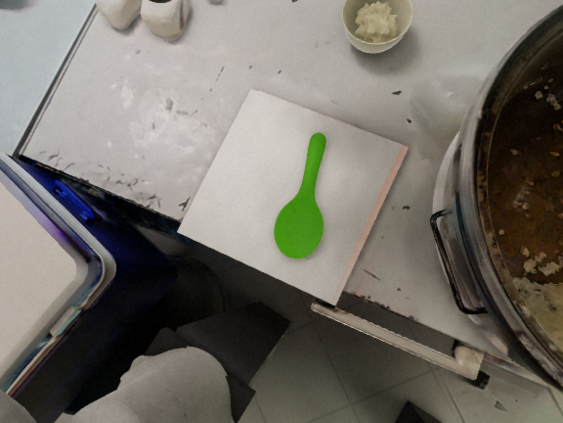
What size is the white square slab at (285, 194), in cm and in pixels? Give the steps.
Real size ≈ 27.2 cm
Opposite edges: (253, 267), (322, 115)
Size in the image = √((322 - 253)² + (267 - 115)²) = 167 px
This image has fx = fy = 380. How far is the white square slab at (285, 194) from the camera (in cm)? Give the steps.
Distance from the camera = focal length × real size / size in the image = 380 × 27.2 / 167 = 61.9 cm
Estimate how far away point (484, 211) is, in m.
0.370
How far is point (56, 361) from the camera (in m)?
0.611
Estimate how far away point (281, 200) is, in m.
0.606
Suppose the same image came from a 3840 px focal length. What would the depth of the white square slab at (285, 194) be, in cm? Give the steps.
Distance from the camera = focal length × real size / size in the image = 3840 × 27.2 / 167 = 625.4 cm
